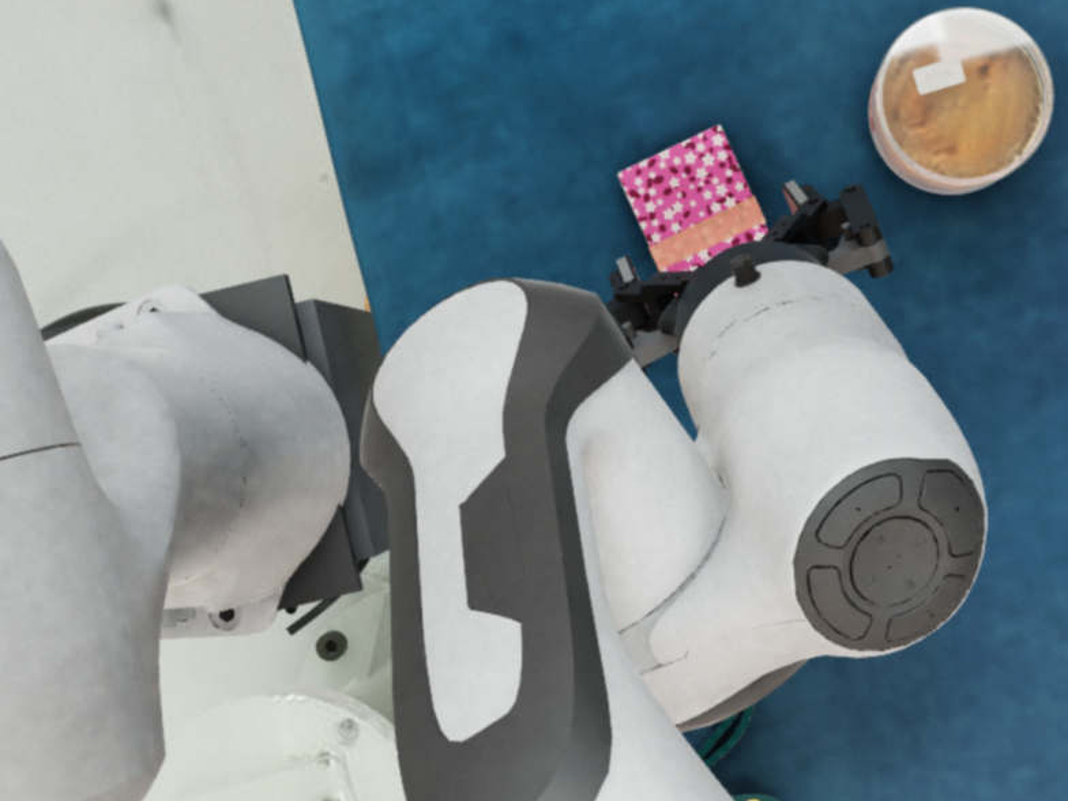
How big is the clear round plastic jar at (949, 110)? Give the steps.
Actual span ≈ 9.5 cm
Edges: (891, 170), (1028, 32)
Span in pixels = sqrt((1028 - 891)^2 + (170 - 32)^2) = 194 px
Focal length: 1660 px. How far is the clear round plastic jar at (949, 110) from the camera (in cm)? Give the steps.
Depth = focal length * actual span / span in pixels = 1660 * 9.5 / 194 = 81.3 cm
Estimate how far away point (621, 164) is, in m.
0.874
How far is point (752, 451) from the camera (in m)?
0.577
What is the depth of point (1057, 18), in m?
0.872
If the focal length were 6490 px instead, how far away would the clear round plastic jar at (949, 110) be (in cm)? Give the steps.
Depth = focal length * actual span / span in pixels = 6490 * 9.5 / 194 = 317.8 cm
